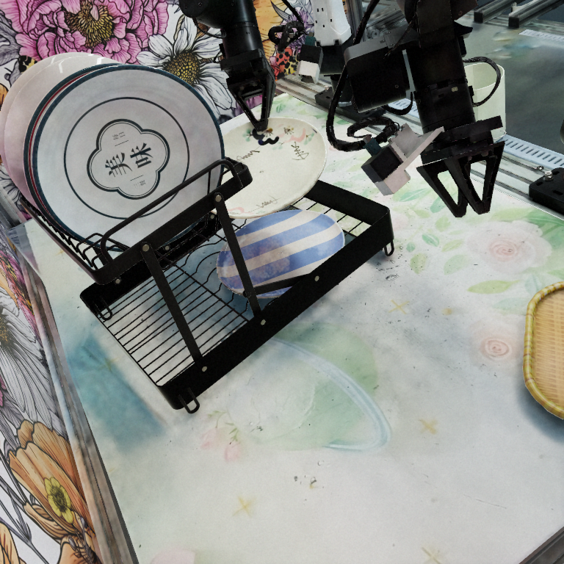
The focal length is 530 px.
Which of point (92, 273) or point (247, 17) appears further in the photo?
point (247, 17)

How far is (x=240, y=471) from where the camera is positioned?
59.8 cm

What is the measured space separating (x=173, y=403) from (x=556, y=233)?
22.35 inches

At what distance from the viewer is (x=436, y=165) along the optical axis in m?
0.643

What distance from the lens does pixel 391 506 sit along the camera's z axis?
52.7 centimetres

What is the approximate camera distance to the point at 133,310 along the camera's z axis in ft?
2.691

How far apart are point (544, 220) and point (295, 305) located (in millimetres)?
385

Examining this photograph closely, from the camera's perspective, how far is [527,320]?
61.3 cm

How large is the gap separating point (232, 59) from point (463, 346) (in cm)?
51.1

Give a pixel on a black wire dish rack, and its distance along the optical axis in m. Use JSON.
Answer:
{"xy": [290, 302], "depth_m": 0.697}

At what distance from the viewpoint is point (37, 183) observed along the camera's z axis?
1.680ft

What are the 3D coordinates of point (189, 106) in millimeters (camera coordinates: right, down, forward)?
(-98, -185, 557)

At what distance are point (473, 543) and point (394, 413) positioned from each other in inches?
6.13

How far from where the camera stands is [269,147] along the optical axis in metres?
0.794

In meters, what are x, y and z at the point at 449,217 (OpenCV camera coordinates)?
(0.260, -0.100, 0.823)

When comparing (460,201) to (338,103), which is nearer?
(460,201)

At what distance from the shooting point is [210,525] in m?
0.562

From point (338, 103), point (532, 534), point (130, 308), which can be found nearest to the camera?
point (532, 534)
